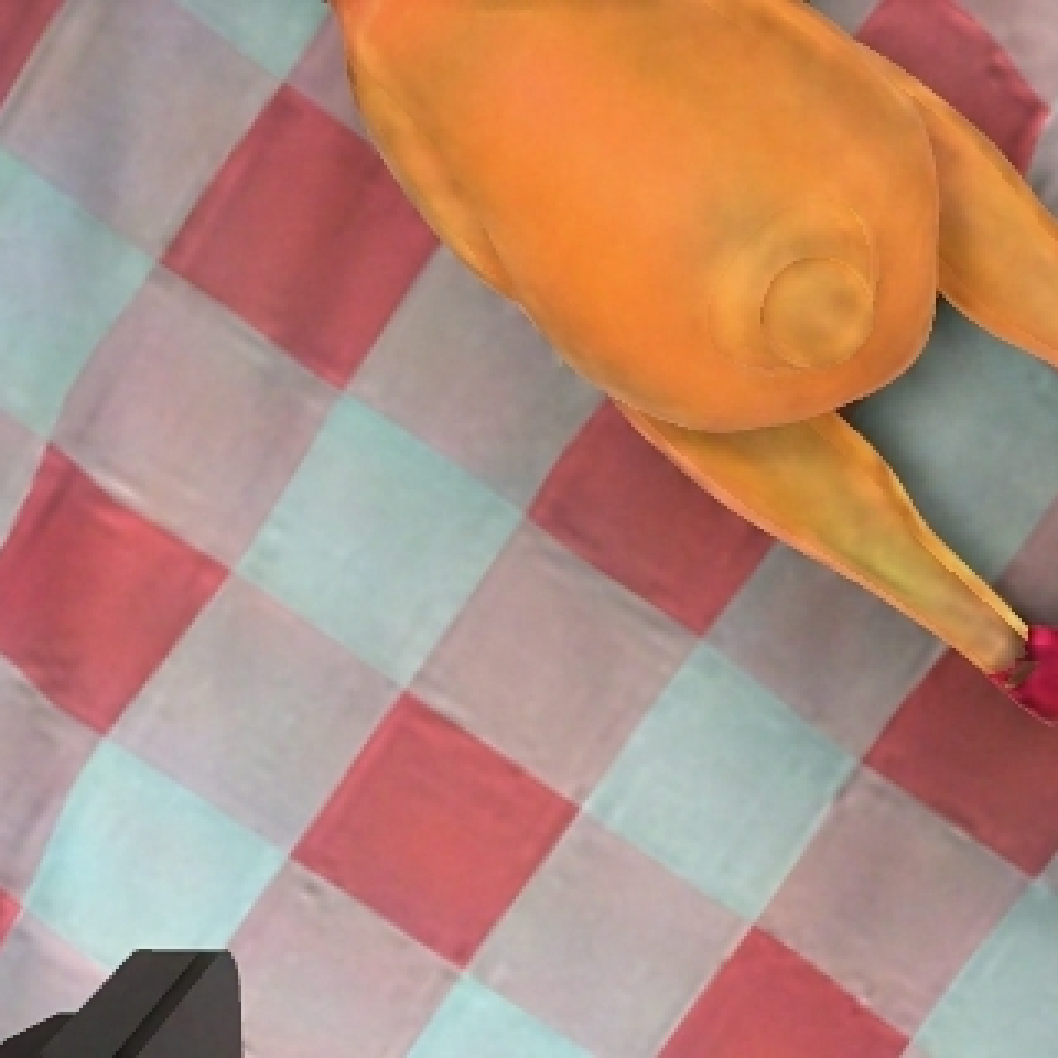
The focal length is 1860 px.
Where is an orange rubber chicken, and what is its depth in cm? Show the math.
Location: (719, 309)
Endpoints: (649, 439), (958, 115)
Size in the image = √((958 - 649)² + (439 - 115)²) = 448 px
True size ≈ 7.4 cm
Distance from the camera = focal length × true size / size in the image = 1860 × 7.4 / 448 = 30.7 cm
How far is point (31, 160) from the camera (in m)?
0.339
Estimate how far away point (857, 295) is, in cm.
27.8
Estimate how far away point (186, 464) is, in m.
0.349
